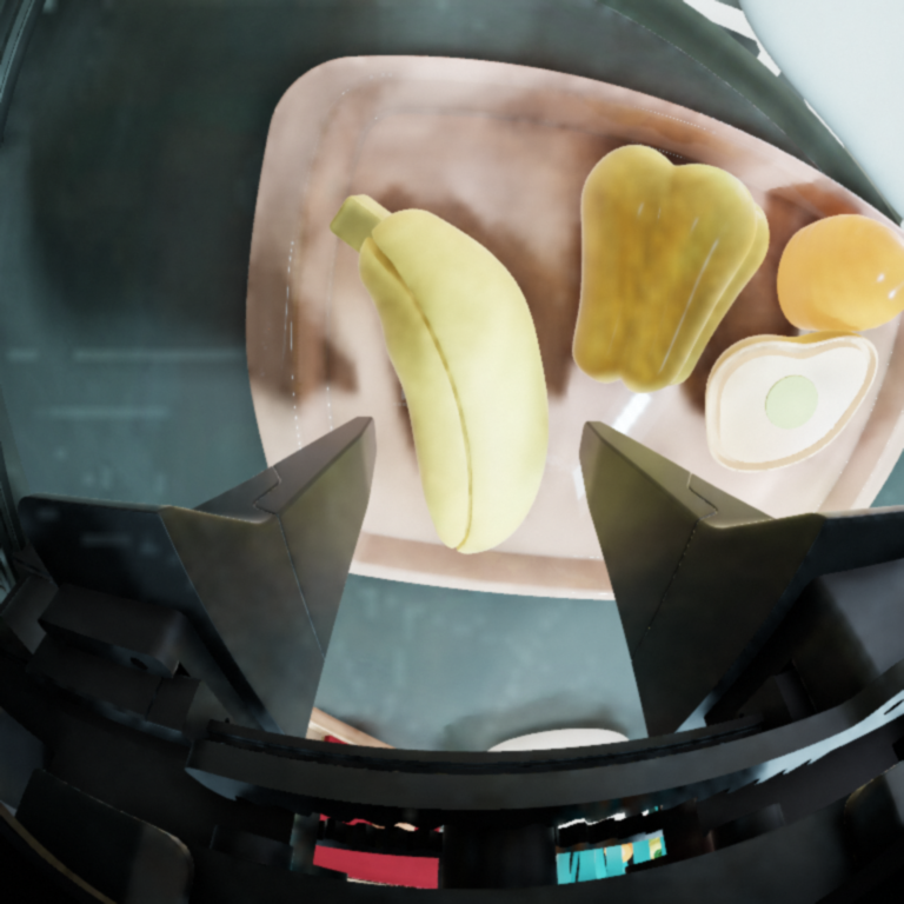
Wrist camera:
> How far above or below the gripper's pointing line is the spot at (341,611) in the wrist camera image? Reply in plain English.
Go 0.094 meters down.
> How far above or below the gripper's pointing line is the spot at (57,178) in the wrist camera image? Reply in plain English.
Go 0.086 meters up.
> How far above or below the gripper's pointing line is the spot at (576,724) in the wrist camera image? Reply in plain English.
Go 0.211 meters down.
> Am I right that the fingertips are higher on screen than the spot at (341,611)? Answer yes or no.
Yes.
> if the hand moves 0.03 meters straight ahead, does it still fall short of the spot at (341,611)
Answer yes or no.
No.
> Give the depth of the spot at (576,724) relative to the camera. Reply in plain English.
That's 0.234 meters.
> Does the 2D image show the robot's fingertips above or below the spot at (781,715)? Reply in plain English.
The robot's fingertips appear above the spot at (781,715) in the 2D image.
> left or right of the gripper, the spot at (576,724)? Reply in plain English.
Right!
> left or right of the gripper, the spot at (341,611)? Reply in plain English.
That's left.
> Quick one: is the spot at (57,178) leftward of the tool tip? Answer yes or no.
Yes.
